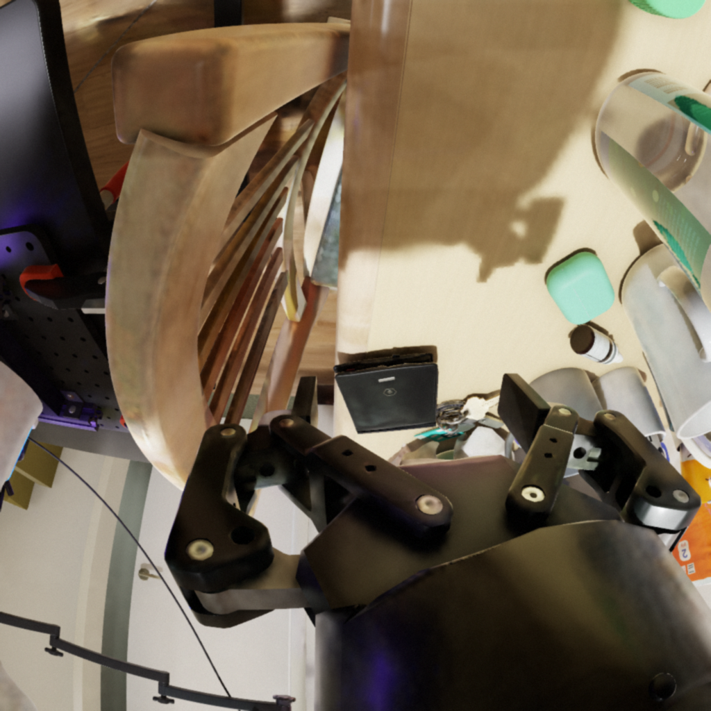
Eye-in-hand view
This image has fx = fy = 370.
> camera-to-keys at pixel (475, 412) minus camera-to-dropper bottle at pixel (599, 350), in millimetres? Leave out the unit.
97
> Need depth of the black wallet at pixel (373, 387) from the camera. Use millimetres. Leave out the unit.
299
> Which has the larger distance to the camera, the point at (350, 255) or the chair at pixel (178, 131)?
point at (350, 255)
> What's the distance from my viewpoint to the point at (425, 405), in millimetres? Leave out the unit.
328
> i need the depth for the point at (165, 201)
Use millimetres. Leave out the unit.
84
> What depth would a depth sensor at the camera report for the point at (148, 237), in millimetres? Leave out the unit.
91
> distance camera the point at (566, 514)
Use millimetres. Leave out the unit.
76
> I'm wondering how far the point at (305, 350) is from the black wallet at pixel (373, 387). Use millimetres. Leave out the unit.
1284
